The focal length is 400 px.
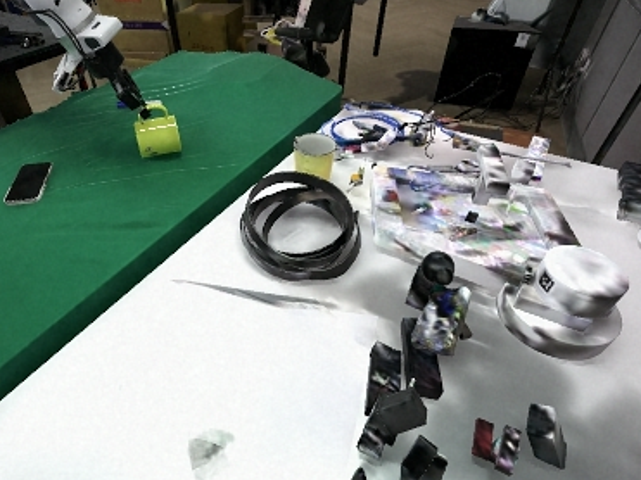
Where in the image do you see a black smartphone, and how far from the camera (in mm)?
(37, 175), 827 mm

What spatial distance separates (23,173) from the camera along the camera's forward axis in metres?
0.828

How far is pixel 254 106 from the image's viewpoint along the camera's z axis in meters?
1.152

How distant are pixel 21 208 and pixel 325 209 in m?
0.642

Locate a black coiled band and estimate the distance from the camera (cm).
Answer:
(272, 254), 70.5 cm

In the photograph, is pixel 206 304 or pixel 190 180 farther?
pixel 190 180

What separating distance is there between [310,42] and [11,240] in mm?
1714

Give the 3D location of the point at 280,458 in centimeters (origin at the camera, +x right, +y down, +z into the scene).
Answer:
(-5.4, 26.8, 50.5)

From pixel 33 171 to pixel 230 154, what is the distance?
0.460 meters

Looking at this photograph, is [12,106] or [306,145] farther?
[12,106]

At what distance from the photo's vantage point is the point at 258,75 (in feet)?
4.187

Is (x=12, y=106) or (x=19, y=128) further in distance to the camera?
(x=12, y=106)

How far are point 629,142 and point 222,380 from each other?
1933 millimetres

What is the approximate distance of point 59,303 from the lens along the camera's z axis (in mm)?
601

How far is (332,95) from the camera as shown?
4.017ft

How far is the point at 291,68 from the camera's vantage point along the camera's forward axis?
1.349m

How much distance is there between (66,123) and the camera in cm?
102.2

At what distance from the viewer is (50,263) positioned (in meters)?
0.657

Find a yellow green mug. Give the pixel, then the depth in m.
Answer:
(149, 135), 0.871 m

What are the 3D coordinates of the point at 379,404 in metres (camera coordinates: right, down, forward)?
(0.063, 0.194, 0.502)
